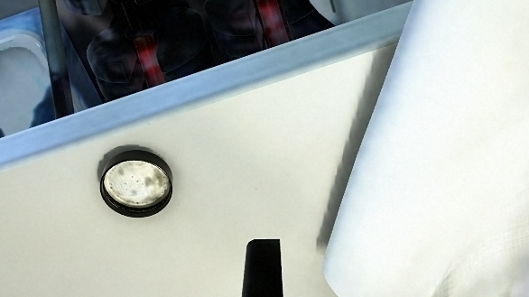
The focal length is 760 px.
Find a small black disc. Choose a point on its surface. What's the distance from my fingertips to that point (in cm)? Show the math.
Where the fingertips would meet: pixel (406, 272), depth ≈ 16.8 cm
Small black disc: pixel (130, 190), depth ≈ 54.3 cm
Forward = object depth - fingertip depth = 54.3 - 16.8 = 37.5 cm
Right of the fingertips ≈ -13.3 cm
Down from the fingertips ≈ 1.6 cm
Total distance = sqrt(forward^2 + right^2 + down^2) = sqrt(37.5^2 + (-13.3)^2 + 1.6^2) = 39.8 cm
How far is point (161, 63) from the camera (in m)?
1.185
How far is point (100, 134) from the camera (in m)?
0.525
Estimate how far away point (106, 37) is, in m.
1.282
